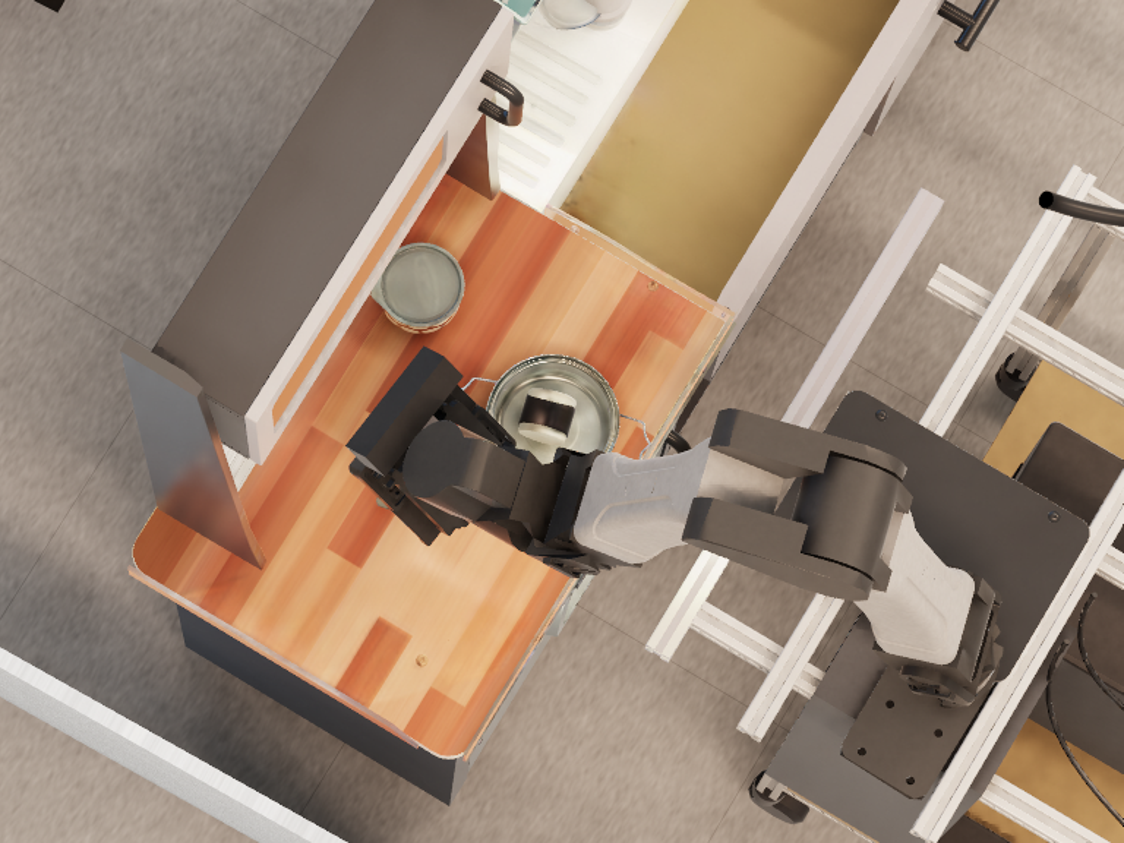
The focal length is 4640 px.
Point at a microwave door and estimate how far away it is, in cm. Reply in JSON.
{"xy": [312, 337], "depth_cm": 296.2}
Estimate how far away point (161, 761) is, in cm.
323.7
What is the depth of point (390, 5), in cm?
300.0
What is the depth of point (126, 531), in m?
3.957
